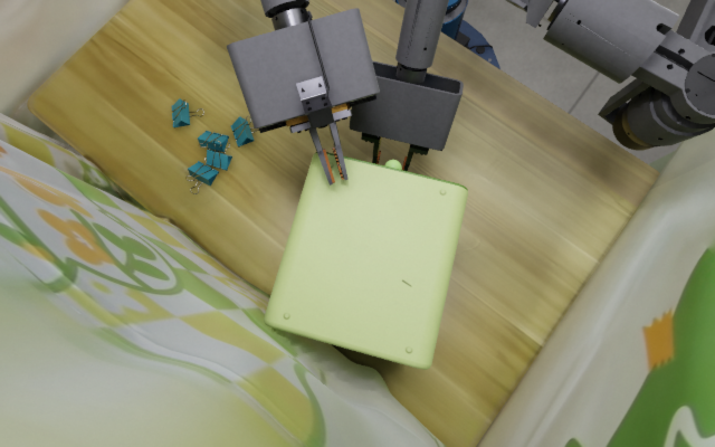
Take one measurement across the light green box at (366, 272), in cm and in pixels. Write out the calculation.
Physical span ≈ 22.9 cm
Edges: (345, 348), (398, 160)
Span in pixels = √((398 − 345)² + (348 − 160)²) = 195 px
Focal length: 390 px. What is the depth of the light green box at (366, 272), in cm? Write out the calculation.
Depth = focal length × physical span / span in pixels = 390 × 22.9 / 195 = 45.8 cm
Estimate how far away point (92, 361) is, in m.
0.158
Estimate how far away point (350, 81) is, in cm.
39.7
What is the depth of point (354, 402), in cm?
38.0
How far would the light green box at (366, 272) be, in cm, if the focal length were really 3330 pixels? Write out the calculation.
Depth = focal length × physical span / span in pixels = 3330 × 22.9 / 195 = 391.1 cm
